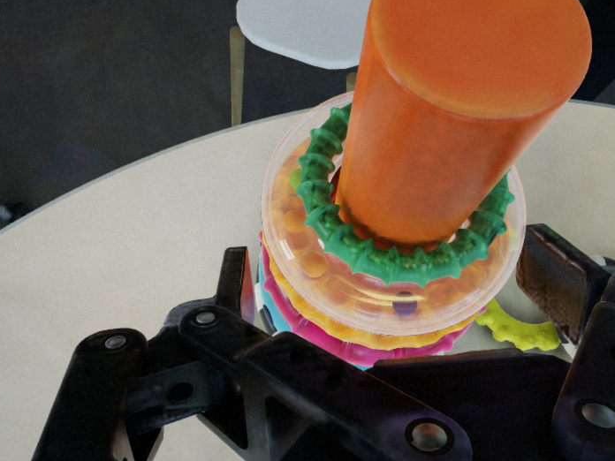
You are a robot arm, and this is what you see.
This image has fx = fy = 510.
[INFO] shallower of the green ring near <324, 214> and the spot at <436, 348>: The green ring near <324, 214>.
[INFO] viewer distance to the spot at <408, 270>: 0.137 m.
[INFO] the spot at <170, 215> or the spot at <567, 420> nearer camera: The spot at <567, 420>.
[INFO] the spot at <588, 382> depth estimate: 0.080 m.
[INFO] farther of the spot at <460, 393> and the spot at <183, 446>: The spot at <183, 446>.
